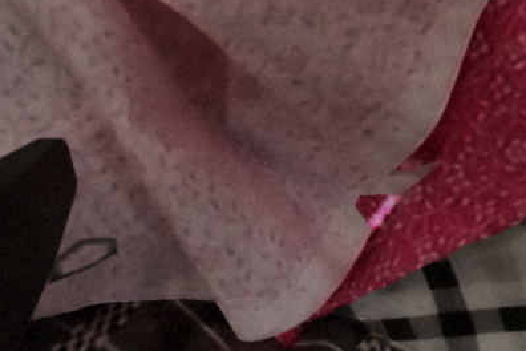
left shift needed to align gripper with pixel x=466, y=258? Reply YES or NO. NO.
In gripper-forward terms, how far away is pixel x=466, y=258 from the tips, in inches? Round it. 3 inches along the approach axis.
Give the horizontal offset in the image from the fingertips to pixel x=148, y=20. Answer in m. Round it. Roughly 0.05 meters left.
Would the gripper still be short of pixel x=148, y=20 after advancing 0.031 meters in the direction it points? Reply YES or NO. YES.
